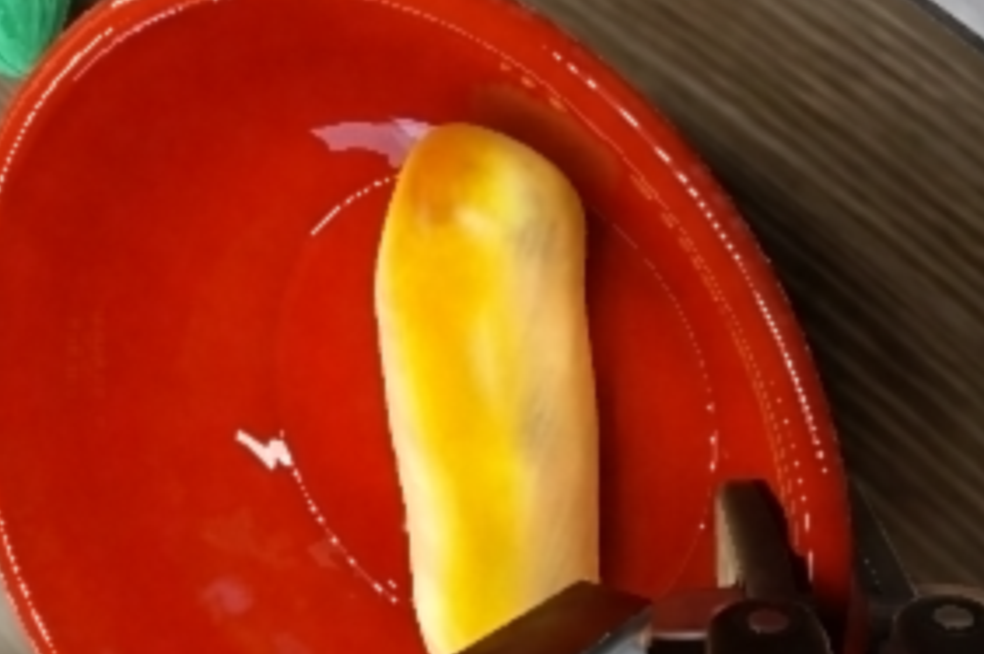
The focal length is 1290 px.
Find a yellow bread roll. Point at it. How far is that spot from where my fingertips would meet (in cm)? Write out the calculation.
Where the fingertips would meet: pixel (786, 544), depth: about 17.1 cm
Yellow bread roll: pixel (488, 547), depth: about 19.7 cm
Ahead = object depth - fingertip depth = 19.7 - 17.1 = 2.6 cm
Right of the fingertips: about -4.0 cm
Down from the fingertips: about 0.2 cm
Straight-line distance = sqrt(ahead^2 + right^2 + down^2) = sqrt(2.6^2 + (-4.0)^2 + 0.2^2) = 4.8 cm
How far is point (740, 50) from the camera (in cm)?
19.5
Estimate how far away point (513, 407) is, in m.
0.189
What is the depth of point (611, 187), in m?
0.187
